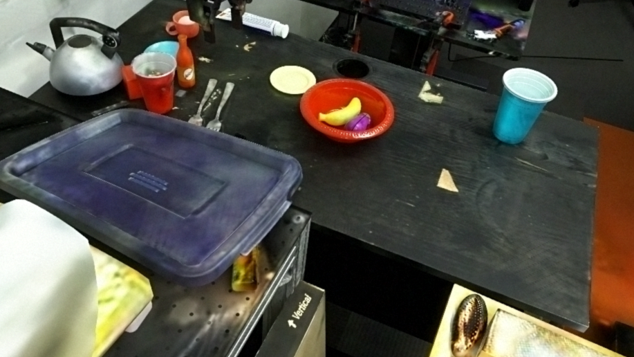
Does the blue cup seen at (x=528, y=90) lie farther from the camera than the dark plastic bin lid seen at (x=101, y=172)? Write 1 for yes and 0 for no. -> 1
Judging by depth only, is the yellow banana seen at (x=333, y=118) nearer to the viewer than the long carton seen at (x=284, y=341)? Write 1 for yes and 0 for no. -> 0
Camera distance of the spot at (x=415, y=41)? Reply in plain English. -> From the lens, the spot at (x=415, y=41) is about 146.6 centimetres away.
Determine the distance from the long carton seen at (x=284, y=341) to the grey kettle seen at (x=92, y=72). Reply in plain English. -> The straight-line distance between the long carton seen at (x=284, y=341) and the grey kettle seen at (x=92, y=72) is 60.3 centimetres.
Which lies at the greater depth: the spot at (x=482, y=76) or the grey kettle seen at (x=92, y=72)? Reply in plain English. -> Seen from the camera, of the spot at (x=482, y=76) and the grey kettle seen at (x=92, y=72) the further one is the spot at (x=482, y=76).
